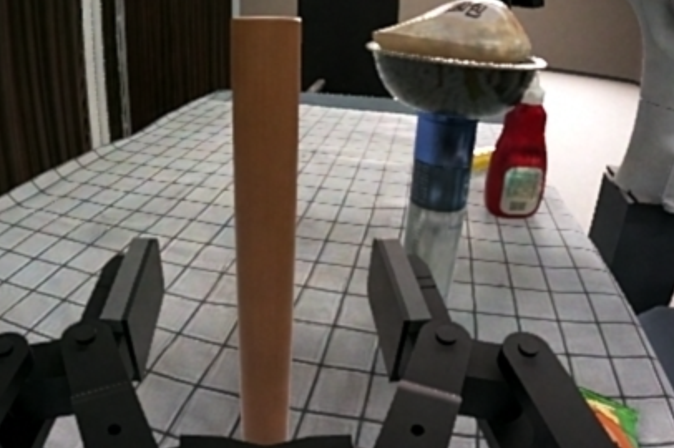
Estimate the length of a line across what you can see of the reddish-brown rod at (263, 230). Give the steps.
Real size ≈ 2.5 cm
Edges: (234, 230), (295, 230)
Size in pixels = 295 - 234 = 61 px
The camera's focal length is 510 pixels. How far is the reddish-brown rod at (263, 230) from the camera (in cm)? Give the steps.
Distance from the camera = focal length * real size / size in pixels = 510 * 2.5 / 61 = 20.9 cm
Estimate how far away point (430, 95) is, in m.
0.312
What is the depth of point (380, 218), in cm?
56.9
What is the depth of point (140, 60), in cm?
135.5
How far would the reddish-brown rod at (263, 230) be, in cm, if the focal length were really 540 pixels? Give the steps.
Distance from the camera = focal length * real size / size in pixels = 540 * 2.5 / 61 = 22.1 cm
